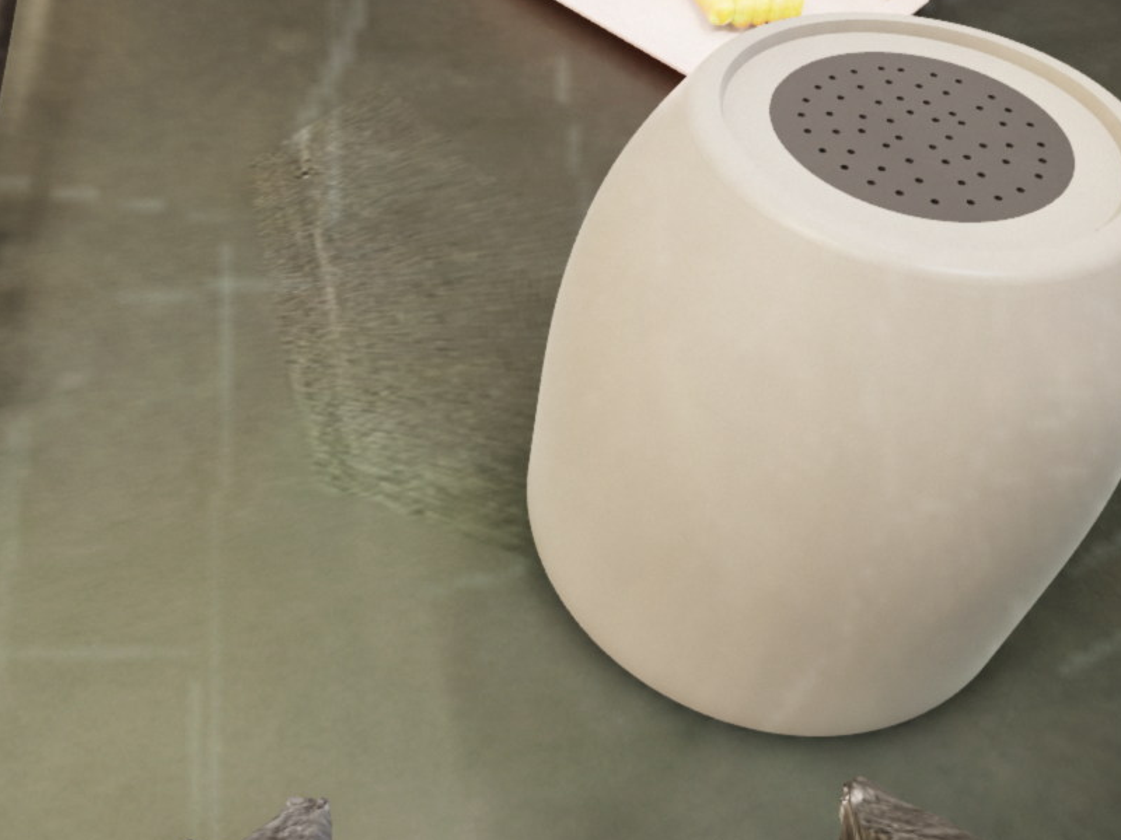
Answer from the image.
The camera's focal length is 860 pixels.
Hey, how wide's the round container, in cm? Close to 9.8 centimeters.
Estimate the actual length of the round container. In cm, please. 14.2 centimeters or so.
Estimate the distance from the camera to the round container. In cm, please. Approximately 12.1 centimeters.
